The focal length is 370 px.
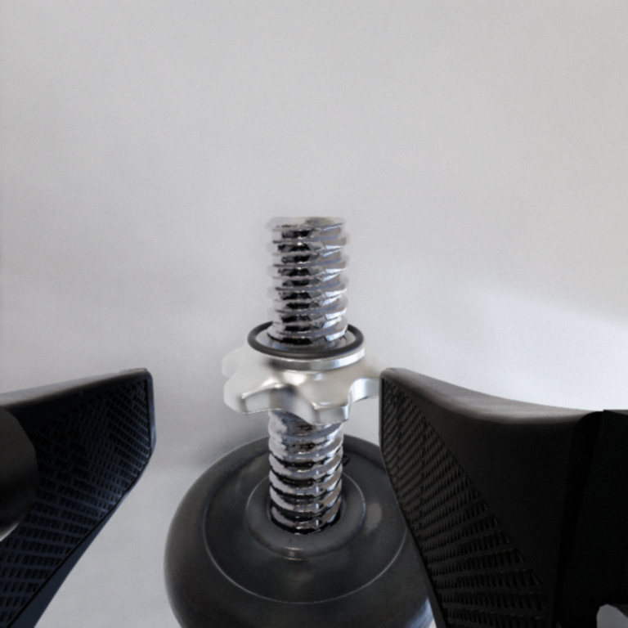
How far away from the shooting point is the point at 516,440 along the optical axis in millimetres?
34

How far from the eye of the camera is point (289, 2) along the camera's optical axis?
132 mm

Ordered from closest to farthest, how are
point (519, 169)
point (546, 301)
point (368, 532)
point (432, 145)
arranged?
point (368, 532), point (432, 145), point (519, 169), point (546, 301)

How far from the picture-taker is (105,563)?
156 mm

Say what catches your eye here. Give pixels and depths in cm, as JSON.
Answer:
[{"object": "silver dumbbell bar", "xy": [312, 244], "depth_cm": 9.5}, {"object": "silver nut", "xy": [253, 366], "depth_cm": 10.3}]

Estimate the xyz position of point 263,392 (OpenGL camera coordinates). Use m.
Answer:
(-0.013, -0.021, -0.098)

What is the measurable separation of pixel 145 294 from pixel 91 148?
0.05 metres

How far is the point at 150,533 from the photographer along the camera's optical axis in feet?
0.53

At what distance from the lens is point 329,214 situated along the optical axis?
6.19 inches

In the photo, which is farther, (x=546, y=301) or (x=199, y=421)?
(x=546, y=301)

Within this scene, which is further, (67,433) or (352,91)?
(352,91)

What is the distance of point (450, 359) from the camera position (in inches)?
8.12

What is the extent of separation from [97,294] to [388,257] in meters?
0.12

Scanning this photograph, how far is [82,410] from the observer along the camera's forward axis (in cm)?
6.8

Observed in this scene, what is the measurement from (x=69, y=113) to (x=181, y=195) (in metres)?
0.04

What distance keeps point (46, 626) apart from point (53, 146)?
186 millimetres

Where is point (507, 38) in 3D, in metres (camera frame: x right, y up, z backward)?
(0.088, 0.125, -0.170)

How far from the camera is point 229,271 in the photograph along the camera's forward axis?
14.7 centimetres
